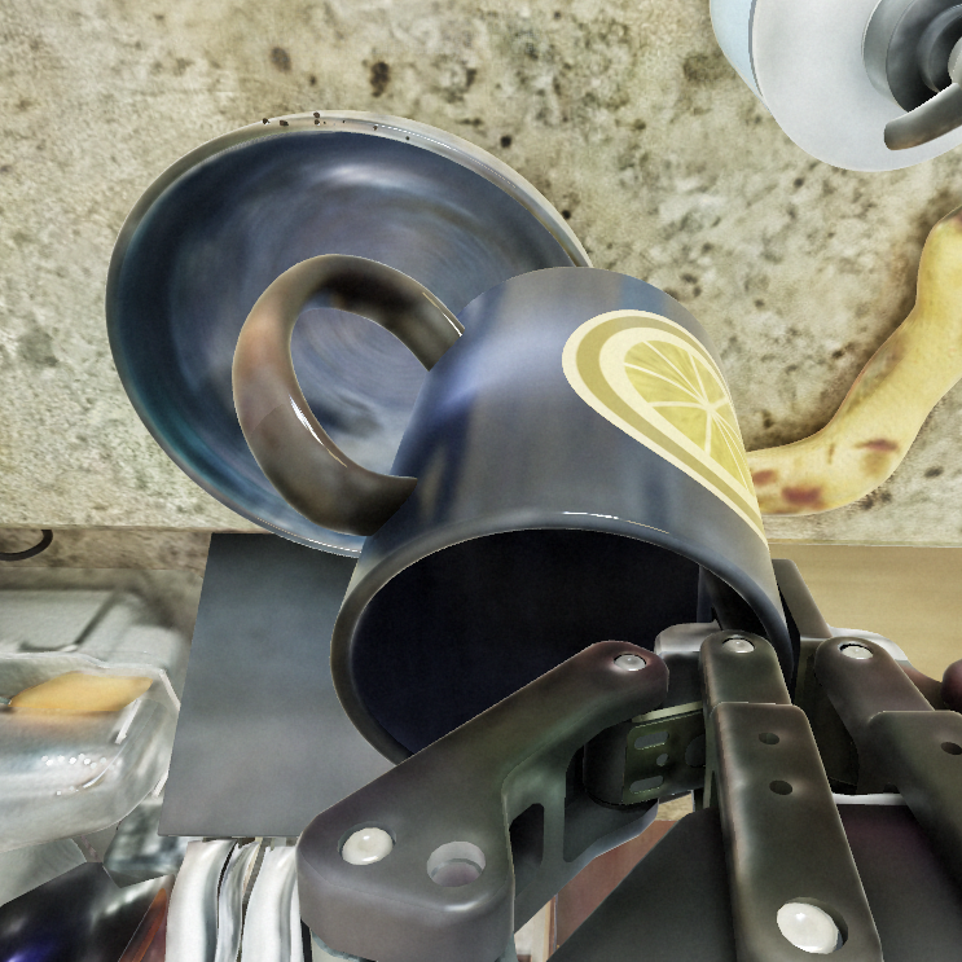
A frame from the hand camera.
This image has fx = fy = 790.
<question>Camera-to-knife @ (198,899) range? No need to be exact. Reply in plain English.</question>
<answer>Seen from the camera, the knife @ (198,899) lies at a depth of 41 cm.</answer>
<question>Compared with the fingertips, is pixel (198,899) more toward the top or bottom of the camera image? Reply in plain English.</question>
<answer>Pixel (198,899) is closer to the bottom edge than the fingertips.</answer>
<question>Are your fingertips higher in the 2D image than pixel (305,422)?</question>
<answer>No.</answer>
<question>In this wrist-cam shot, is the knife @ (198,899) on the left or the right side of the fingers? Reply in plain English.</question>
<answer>To bring the tool in line with the knife @ (198,899), nudge it left.</answer>
